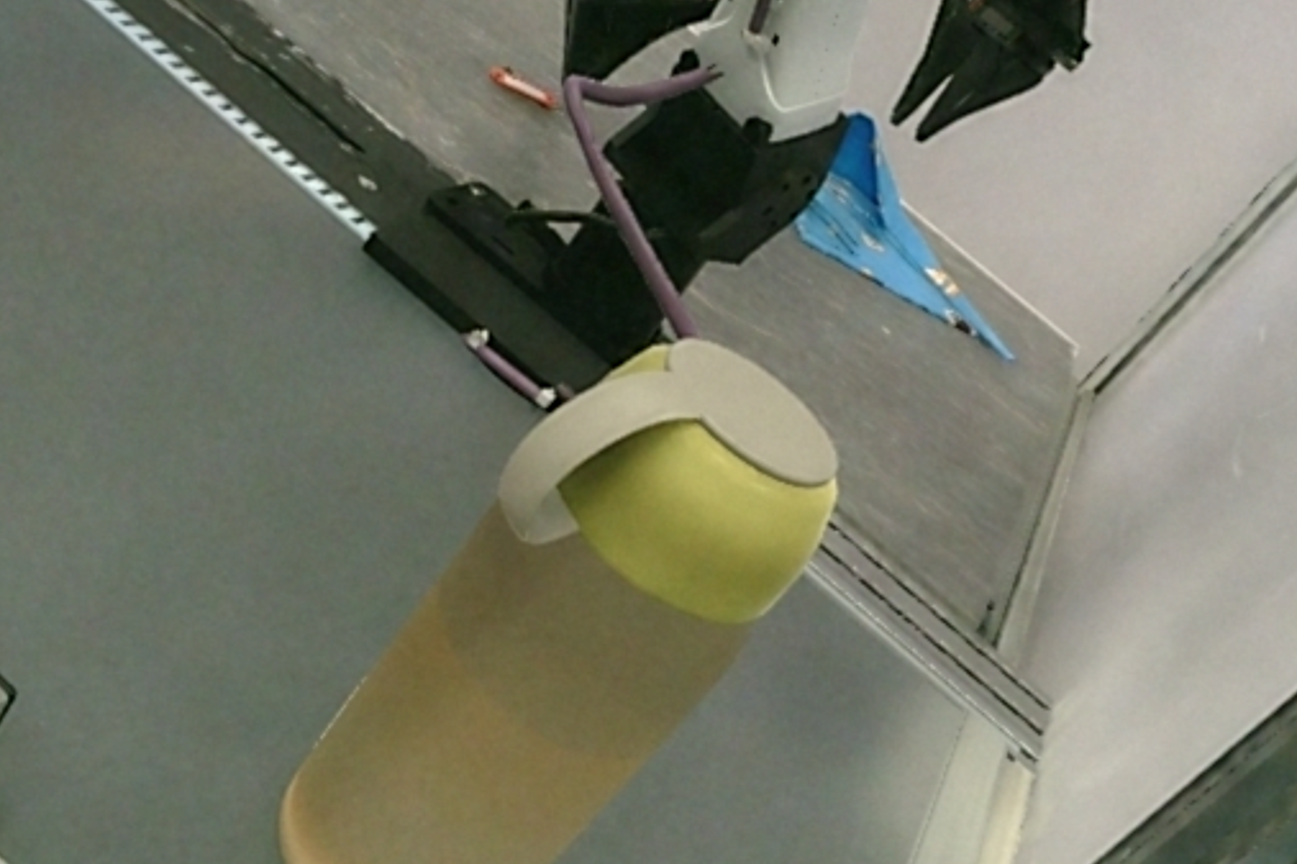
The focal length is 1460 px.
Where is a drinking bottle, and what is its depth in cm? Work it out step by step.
Position in the image: (557, 693)
Opposite edges: (381, 656), (597, 814)
Span in the image = √((597 − 381)² + (814 − 656)²) = 268 px
Physical span ≈ 6.7 cm
Distance from the camera = focal length × physical span ÷ span in the image = 1460 × 6.7 ÷ 268 = 36.5 cm
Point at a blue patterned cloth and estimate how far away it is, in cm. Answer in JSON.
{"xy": [836, 226], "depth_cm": 118.0}
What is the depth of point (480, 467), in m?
0.607
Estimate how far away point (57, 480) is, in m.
0.456
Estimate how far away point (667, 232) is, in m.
0.704
